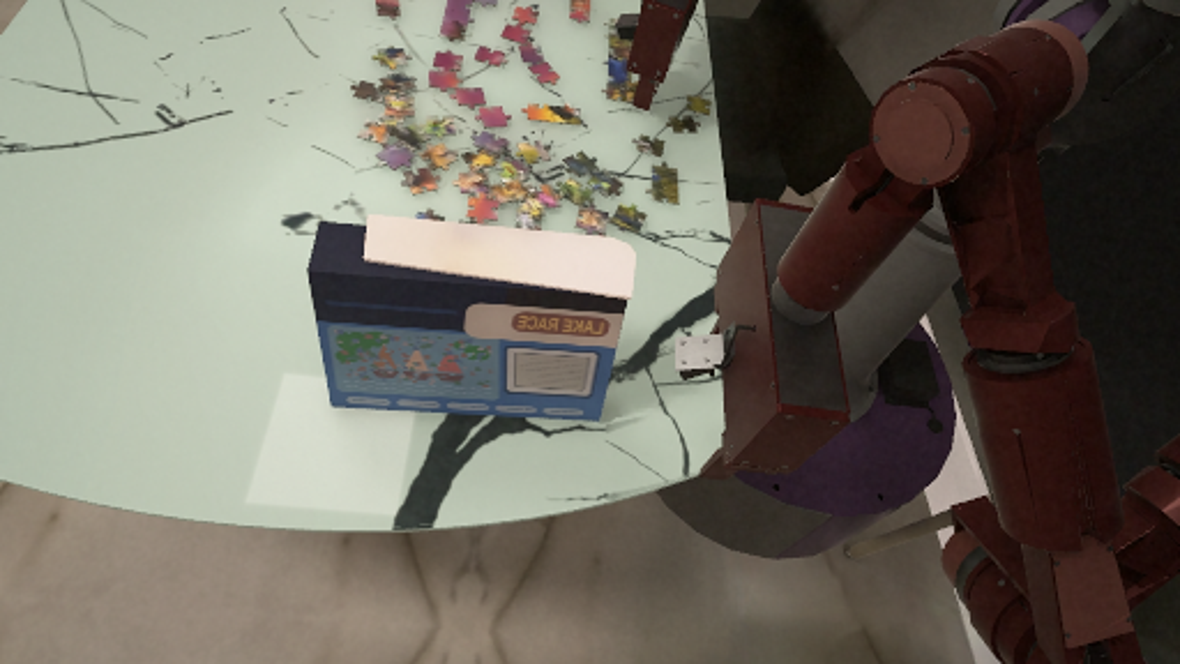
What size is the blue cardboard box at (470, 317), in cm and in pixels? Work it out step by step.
Real size ≈ 21.5 cm
Opposite edges: (313, 308), (621, 326)
Apparent size = √((621 - 313)² + (326 - 308)²) = 309 px
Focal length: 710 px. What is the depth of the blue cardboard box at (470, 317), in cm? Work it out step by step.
Distance = focal length · real size / apparent size = 710 · 21.5 / 309 = 49.4 cm
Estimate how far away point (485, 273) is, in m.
0.478
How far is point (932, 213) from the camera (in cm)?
89.3
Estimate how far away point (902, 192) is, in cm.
34.1
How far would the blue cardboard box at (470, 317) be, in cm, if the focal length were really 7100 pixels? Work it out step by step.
Distance = focal length · real size / apparent size = 7100 · 21.5 / 309 = 494.0 cm
